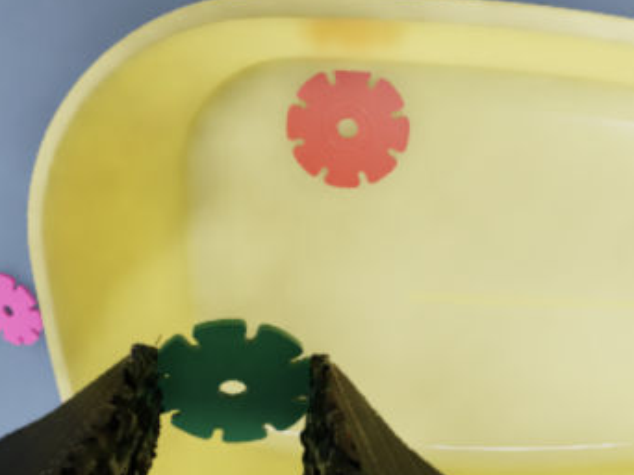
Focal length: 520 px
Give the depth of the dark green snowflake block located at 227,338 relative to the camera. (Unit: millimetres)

90

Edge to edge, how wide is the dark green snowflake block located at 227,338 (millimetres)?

29

